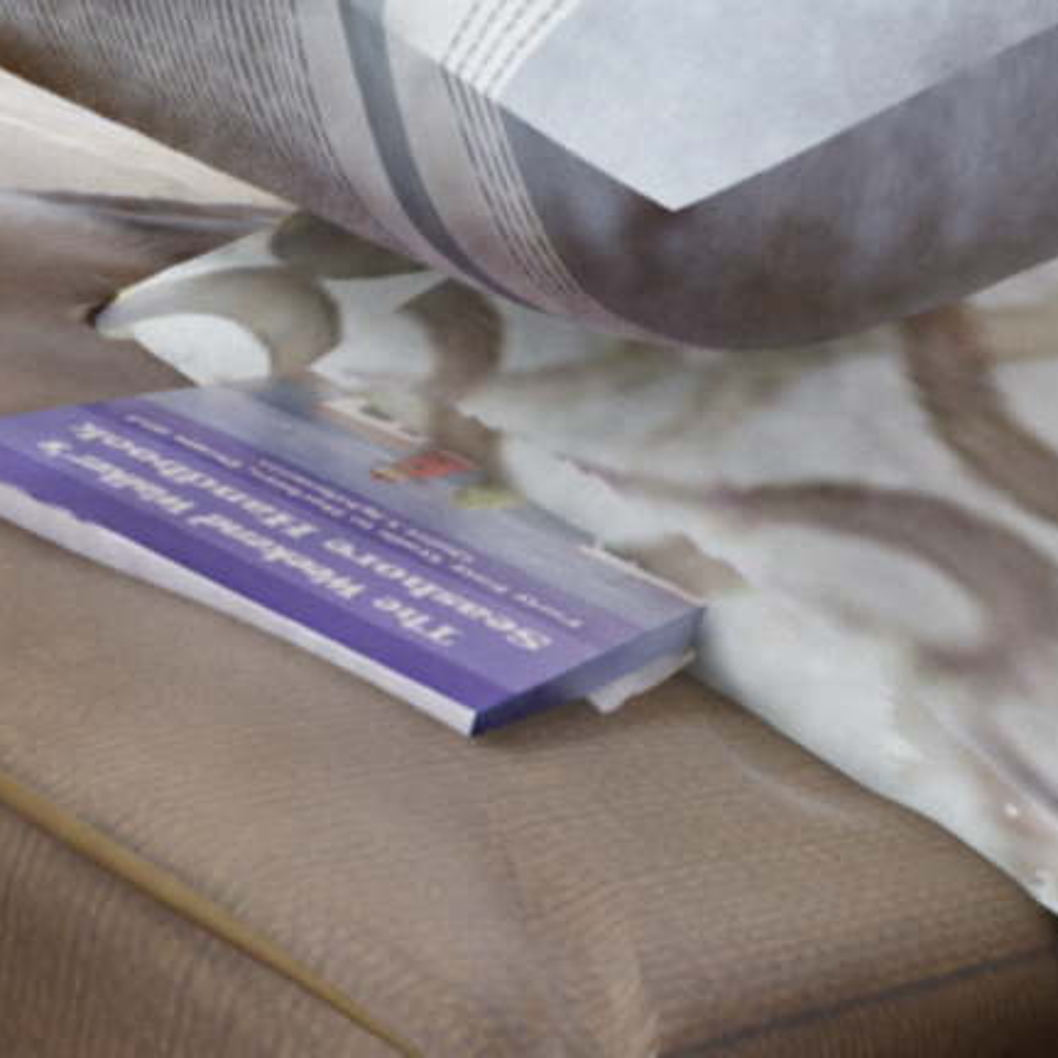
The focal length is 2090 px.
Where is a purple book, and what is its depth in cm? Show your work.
Pixel: (329, 530)
Endpoints: (76, 406), (662, 680)
Apparent span = sqrt((662 - 76)**2 + (680 - 406)**2) = 647 px
Actual span ~ 16.3 cm
Depth = focal length * actual span / apparent span = 2090 * 16.3 / 647 = 52.7 cm
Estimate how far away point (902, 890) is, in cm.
43.3
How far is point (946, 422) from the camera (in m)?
0.537
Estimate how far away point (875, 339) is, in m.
0.563
